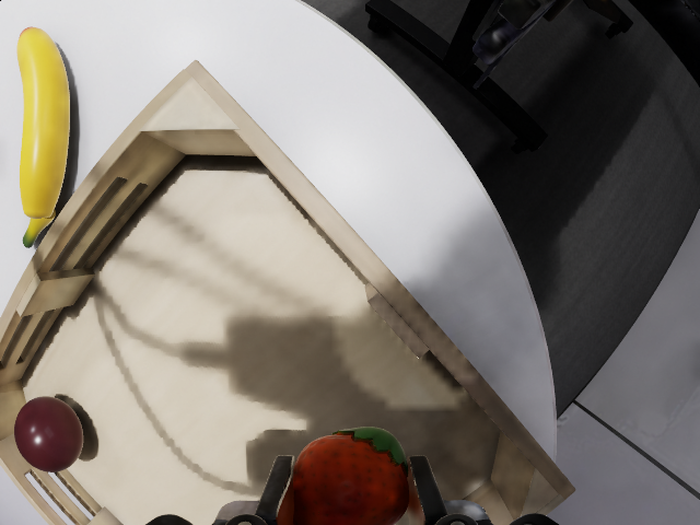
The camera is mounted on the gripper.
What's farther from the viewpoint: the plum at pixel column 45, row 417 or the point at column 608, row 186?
the point at column 608, row 186
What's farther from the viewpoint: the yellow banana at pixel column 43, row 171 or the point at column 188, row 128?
the yellow banana at pixel column 43, row 171
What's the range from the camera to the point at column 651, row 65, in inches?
34.1 inches
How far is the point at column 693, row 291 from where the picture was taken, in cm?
73.6 centimetres
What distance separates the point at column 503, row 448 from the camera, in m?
0.177 metres
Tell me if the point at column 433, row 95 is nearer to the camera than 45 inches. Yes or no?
yes
